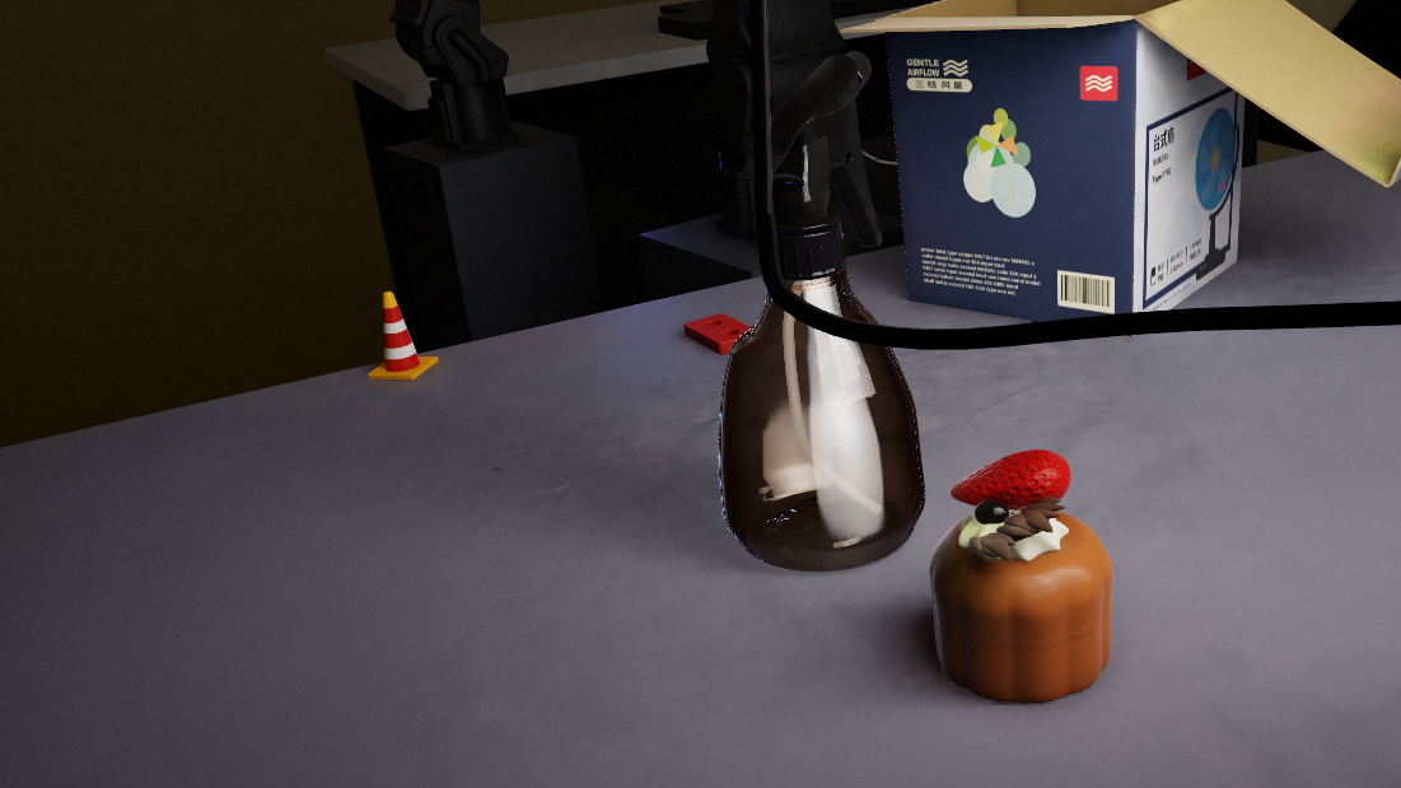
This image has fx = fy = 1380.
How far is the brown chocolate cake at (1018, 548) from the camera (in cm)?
42.0
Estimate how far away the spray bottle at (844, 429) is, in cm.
50.6
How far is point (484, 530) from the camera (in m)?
0.564
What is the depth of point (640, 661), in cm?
46.4
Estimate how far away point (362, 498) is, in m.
0.602
